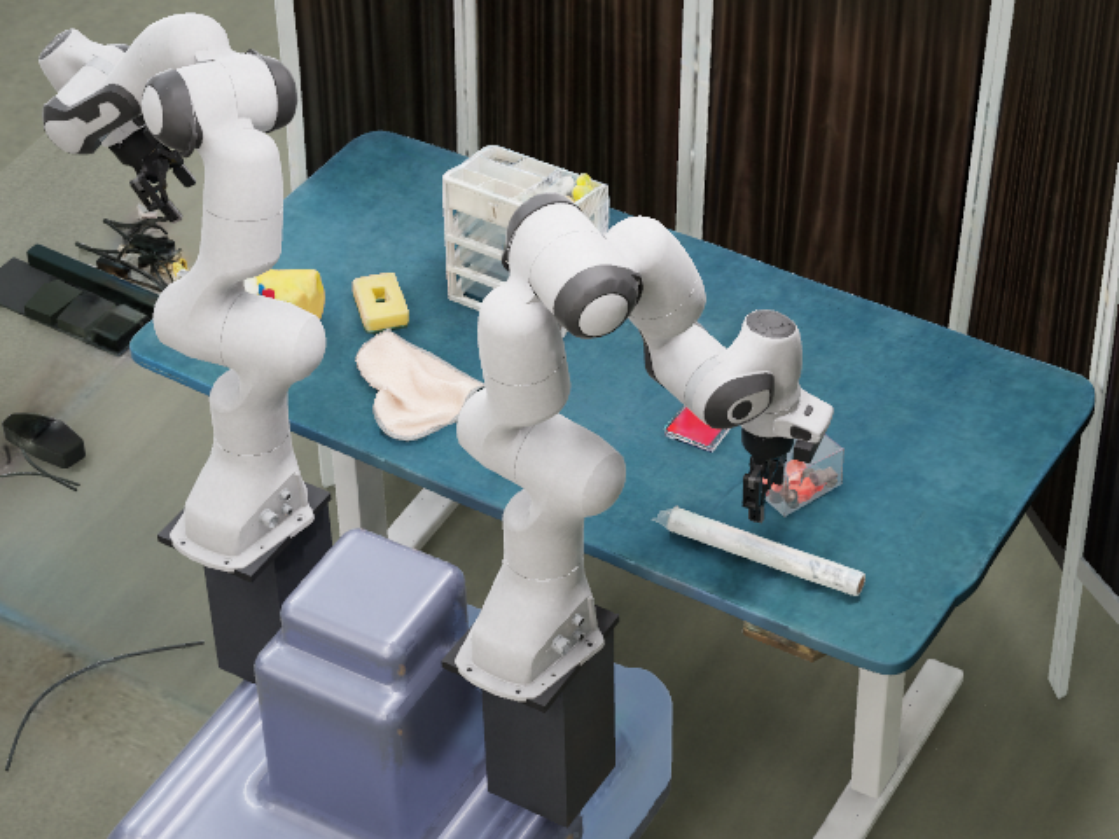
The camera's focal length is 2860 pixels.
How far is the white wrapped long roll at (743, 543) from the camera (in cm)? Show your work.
True size: about 32.6 cm
Endpoints: (659, 513), (863, 586)
Apparent size = sqrt((863 - 659)^2 + (586 - 513)^2) = 217 px
Distance = focal length * true size / apparent size = 2860 * 32.6 / 217 = 429.7 cm
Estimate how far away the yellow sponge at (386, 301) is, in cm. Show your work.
True size: about 7.6 cm
Endpoints: (356, 307), (403, 298)
Apparent size = sqrt((403 - 356)^2 + (307 - 298)^2) = 48 px
Distance = focal length * true size / apparent size = 2860 * 7.6 / 48 = 452.8 cm
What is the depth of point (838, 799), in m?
4.74
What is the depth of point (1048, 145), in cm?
448.7
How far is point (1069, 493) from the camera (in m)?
4.69
